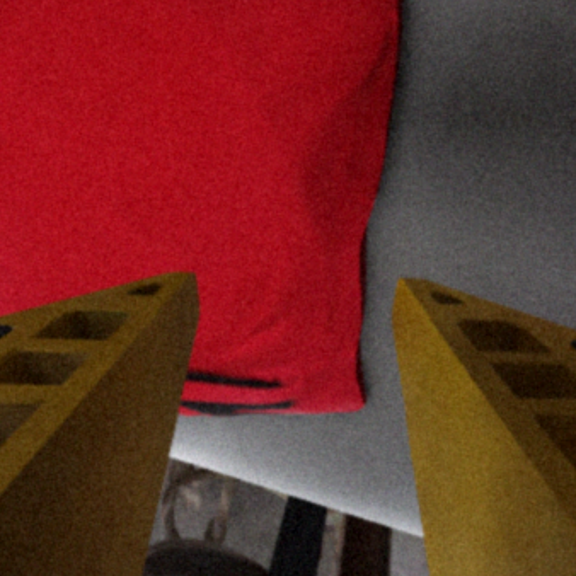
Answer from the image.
<question>The red cloth at (179, 40) and point (34, 241): which is further from the camera?</question>
<answer>point (34, 241)</answer>
<question>At what distance from the camera does point (31, 106) appear? (Unit: inches) Roughly is fine. Number only.</question>
<answer>6</answer>
<question>Please report the distance between the lens and point (542, 350). (Unit: inches) Roughly is fine. Number only.</question>
<answer>3</answer>
<question>How far away from the viewer does point (263, 183) sit? (Unit: inches) Roughly is fine. Number only.</question>
<answer>6</answer>
<question>Need to know the nearer one: point (167, 99) or point (445, 271).</question>
<answer>point (167, 99)</answer>
